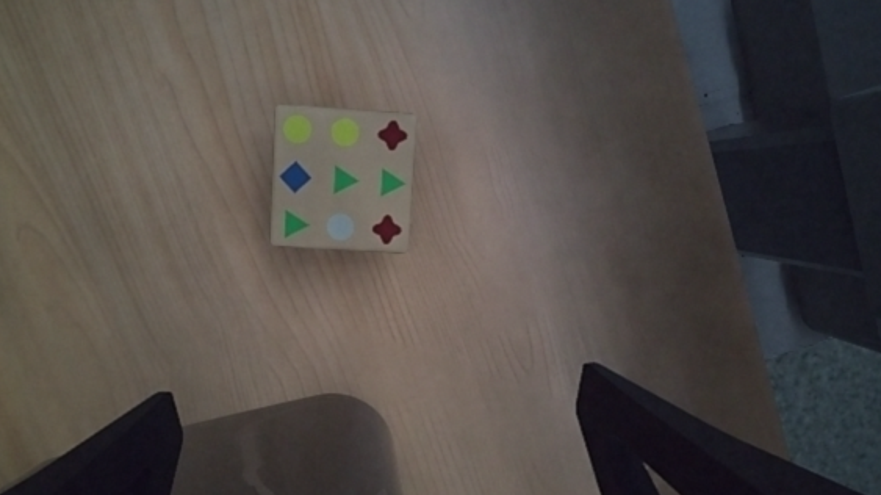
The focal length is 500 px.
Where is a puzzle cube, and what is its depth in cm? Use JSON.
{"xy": [340, 202], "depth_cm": 19.7}
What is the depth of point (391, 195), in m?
0.20
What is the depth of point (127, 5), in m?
0.24
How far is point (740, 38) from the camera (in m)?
0.61
